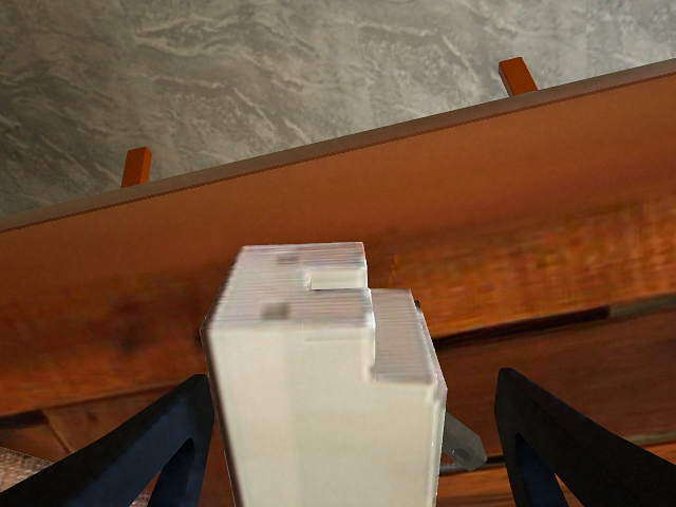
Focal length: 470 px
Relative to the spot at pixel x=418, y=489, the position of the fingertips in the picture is higher.
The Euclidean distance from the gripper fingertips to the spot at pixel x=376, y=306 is 2.1 cm.
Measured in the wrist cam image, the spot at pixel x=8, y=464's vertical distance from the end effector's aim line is 4.5 cm down.
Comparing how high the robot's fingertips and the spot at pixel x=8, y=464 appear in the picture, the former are higher.
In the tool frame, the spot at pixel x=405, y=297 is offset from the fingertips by 1.3 cm right, 1.9 cm up and 1.3 cm forward.
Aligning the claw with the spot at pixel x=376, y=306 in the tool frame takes 0.6 cm right and 1.9 cm up.
